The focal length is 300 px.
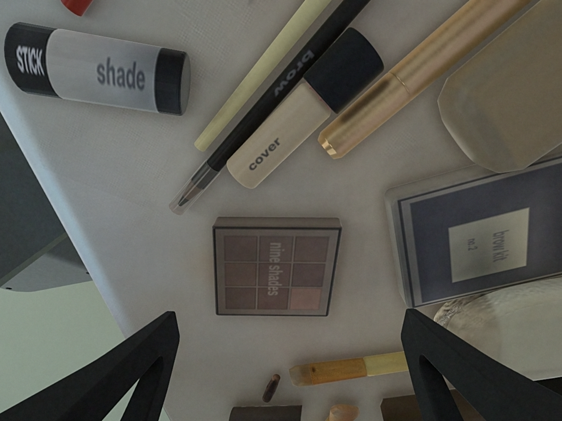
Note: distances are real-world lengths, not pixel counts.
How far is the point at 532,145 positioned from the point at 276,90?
9.9cm

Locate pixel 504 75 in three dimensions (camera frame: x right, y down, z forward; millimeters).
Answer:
(77, -47, 104)

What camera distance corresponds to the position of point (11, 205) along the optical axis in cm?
30.3

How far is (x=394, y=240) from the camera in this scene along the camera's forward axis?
0.151 m

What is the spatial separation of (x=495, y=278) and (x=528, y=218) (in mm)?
34

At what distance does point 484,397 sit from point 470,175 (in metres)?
0.096

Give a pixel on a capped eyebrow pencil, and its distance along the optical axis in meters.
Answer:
[196,182], 0.139 meters

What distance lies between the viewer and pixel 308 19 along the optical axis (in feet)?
0.375

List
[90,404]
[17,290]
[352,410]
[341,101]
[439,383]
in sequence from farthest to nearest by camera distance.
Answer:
[17,290]
[352,410]
[341,101]
[439,383]
[90,404]

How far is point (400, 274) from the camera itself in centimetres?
15.6

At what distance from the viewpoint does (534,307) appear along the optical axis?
143 millimetres

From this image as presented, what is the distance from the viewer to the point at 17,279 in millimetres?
597

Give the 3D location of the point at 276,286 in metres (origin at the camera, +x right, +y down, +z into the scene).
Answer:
(-0.002, 0.040, 0.160)

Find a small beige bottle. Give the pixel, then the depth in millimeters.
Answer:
(303,115), 117 millimeters

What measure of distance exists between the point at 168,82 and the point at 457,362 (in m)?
0.123

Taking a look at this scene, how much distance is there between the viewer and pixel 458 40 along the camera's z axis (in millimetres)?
110

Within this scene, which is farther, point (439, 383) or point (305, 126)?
point (305, 126)

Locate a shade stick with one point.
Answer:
(131, 62)

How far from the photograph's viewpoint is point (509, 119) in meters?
0.108

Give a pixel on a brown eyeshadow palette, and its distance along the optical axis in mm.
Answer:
(279, 252), 152 mm

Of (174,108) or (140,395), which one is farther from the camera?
(174,108)

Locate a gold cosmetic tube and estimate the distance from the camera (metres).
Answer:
[364, 119], 0.121 metres
